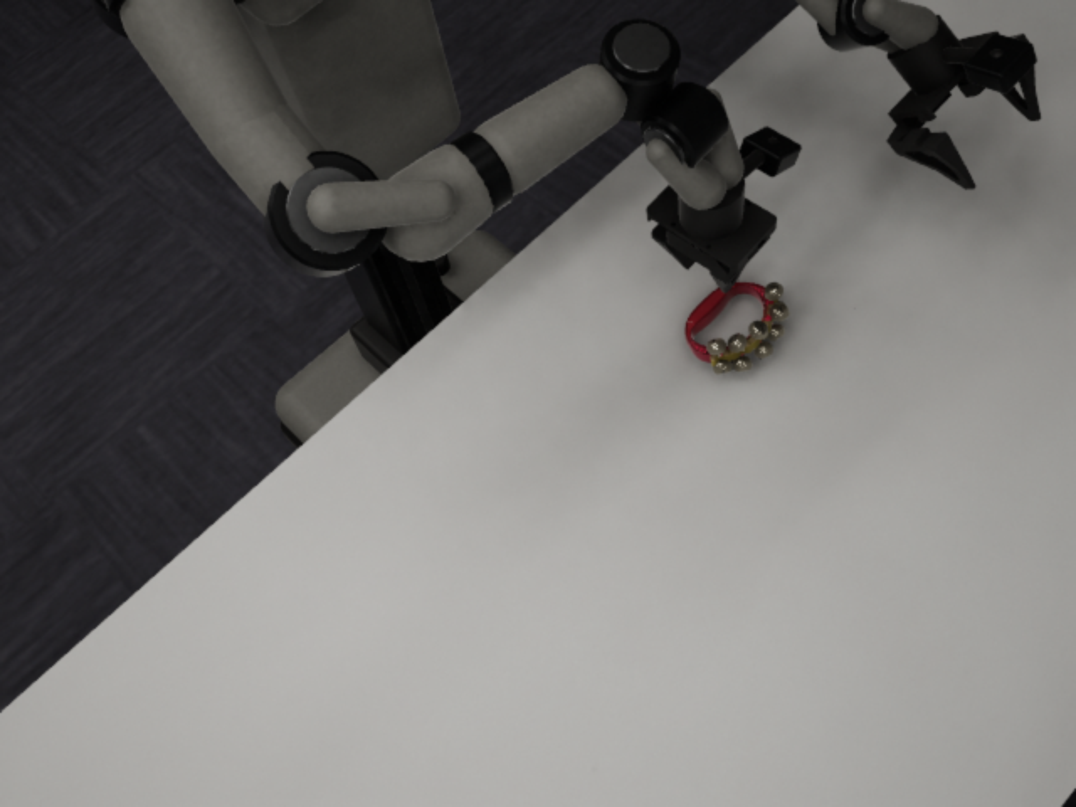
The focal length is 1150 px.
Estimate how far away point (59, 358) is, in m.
2.171
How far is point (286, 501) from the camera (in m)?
1.134
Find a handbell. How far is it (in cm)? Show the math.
Pixel: (708, 310)
Opposite edges: (686, 341), (789, 314)
Span in the image = sqrt((789 - 686)**2 + (341 - 314)**2) = 106 px
Actual span ~ 10.4 cm
Distance = focal length * actual span / span in the image = 1150 * 10.4 / 106 = 112.8 cm
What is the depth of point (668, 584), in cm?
104.6
